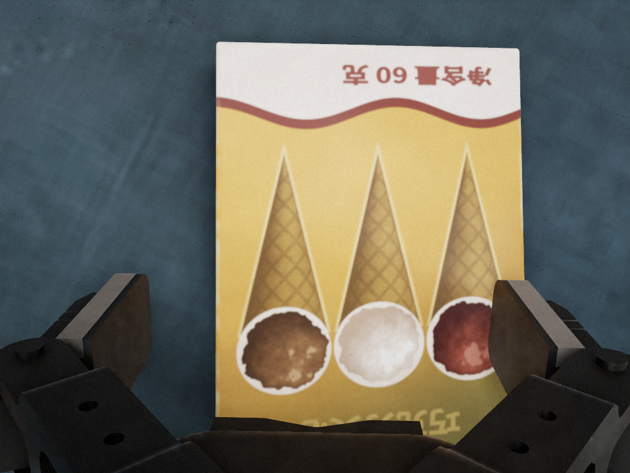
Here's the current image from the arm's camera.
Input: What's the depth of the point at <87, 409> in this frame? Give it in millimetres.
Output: 83
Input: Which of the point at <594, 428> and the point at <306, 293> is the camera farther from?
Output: point at <306, 293>
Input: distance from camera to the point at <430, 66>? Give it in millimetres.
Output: 168
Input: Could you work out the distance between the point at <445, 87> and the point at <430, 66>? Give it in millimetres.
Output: 7
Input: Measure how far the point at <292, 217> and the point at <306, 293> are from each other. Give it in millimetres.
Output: 21
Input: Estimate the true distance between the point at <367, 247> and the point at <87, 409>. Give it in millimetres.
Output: 96
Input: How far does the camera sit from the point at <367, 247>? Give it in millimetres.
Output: 165
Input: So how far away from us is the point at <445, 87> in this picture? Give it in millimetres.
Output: 169
